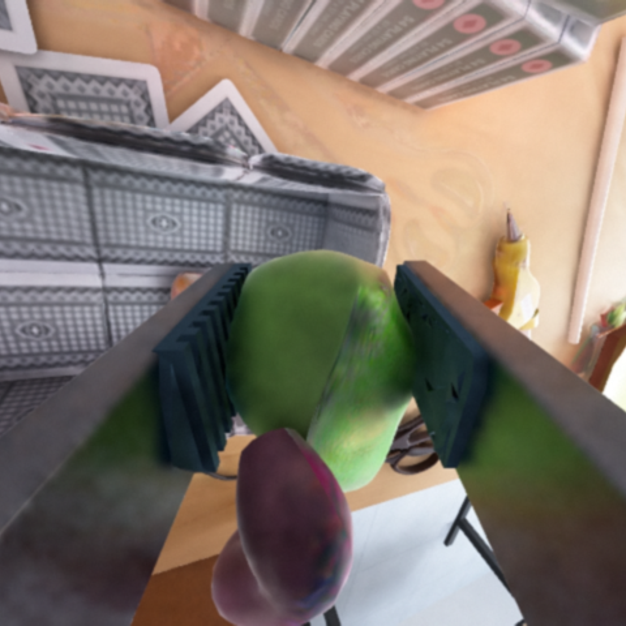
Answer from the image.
[INFO] lateral move to align with the yellow glue gun at 509,271 (centimeters; positive means right): 16.1
[INFO] the yellow glue gun at 509,271 distance from viewpoint (centimeters): 24.5
[INFO] distance, fingertips to the pale thin stick at 611,148 (centimeters): 33.6
